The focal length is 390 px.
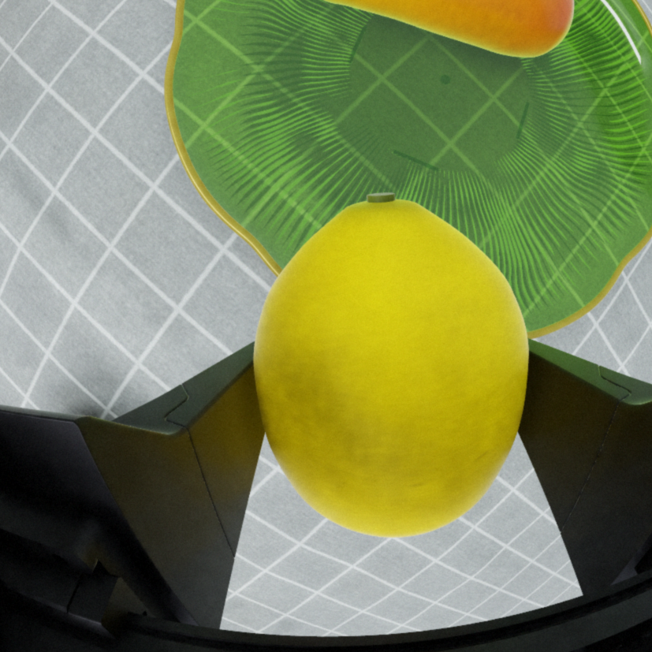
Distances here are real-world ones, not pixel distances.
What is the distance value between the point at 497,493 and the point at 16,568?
0.26 metres

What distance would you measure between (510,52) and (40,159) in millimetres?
240

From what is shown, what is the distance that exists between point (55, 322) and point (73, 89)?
0.12m

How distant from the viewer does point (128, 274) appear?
0.18 metres

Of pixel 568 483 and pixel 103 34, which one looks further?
pixel 103 34

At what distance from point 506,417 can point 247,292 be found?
0.14 metres

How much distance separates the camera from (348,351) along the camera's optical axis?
63mm

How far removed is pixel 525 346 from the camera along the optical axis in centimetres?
7.2

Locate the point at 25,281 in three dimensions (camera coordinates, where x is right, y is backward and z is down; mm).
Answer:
(-167, -173, -22)

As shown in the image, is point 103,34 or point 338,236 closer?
point 338,236

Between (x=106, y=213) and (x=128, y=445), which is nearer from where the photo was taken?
(x=128, y=445)

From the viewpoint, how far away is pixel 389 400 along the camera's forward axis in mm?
61

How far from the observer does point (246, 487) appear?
8.2 centimetres

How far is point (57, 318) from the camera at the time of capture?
180mm

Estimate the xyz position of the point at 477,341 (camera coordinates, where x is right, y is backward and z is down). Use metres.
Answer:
(0.025, -0.063, 0.003)

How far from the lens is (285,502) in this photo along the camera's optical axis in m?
0.22

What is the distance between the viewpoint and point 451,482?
67mm
